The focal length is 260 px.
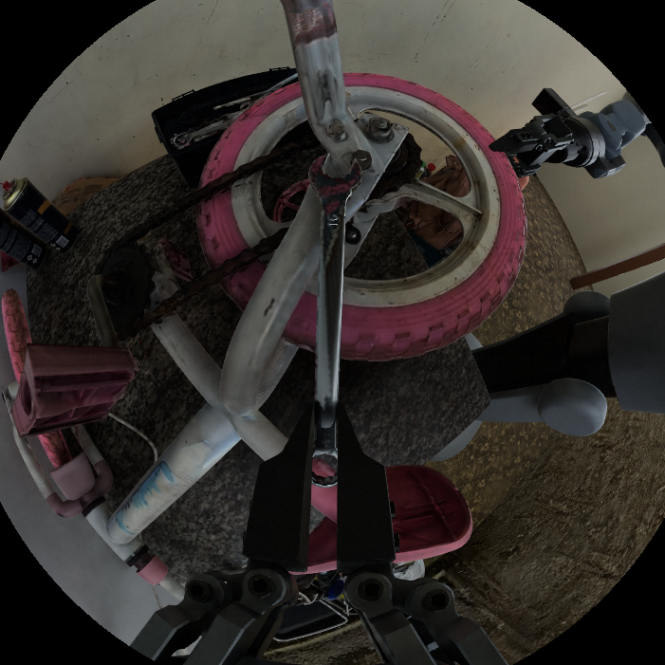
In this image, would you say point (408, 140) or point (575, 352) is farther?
point (575, 352)

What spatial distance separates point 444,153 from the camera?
3.817ft

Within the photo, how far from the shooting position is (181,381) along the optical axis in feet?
0.96

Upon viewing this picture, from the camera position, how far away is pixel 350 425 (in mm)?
79

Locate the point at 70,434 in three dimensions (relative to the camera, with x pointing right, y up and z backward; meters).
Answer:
(-0.403, -0.157, -0.231)

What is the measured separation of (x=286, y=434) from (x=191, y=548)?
25.0cm

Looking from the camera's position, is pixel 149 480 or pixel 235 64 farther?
pixel 235 64

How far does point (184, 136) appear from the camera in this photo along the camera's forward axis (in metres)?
0.29

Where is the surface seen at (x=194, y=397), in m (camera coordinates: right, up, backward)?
(-0.176, -0.084, -0.294)

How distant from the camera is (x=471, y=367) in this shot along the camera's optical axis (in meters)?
0.39

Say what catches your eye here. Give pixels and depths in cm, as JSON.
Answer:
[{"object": "black spray can", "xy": [69, 234], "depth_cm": 24.3}, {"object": "silver wrench", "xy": [331, 215], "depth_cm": 9.7}]

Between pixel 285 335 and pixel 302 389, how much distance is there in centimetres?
17.8

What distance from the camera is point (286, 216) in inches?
14.13

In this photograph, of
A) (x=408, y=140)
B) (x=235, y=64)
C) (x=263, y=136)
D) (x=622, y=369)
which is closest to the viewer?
(x=408, y=140)

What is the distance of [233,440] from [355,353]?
10.7 centimetres

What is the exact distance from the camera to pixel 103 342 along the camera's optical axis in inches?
4.23

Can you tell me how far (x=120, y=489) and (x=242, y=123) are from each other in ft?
1.56

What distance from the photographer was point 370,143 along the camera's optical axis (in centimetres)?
12.5
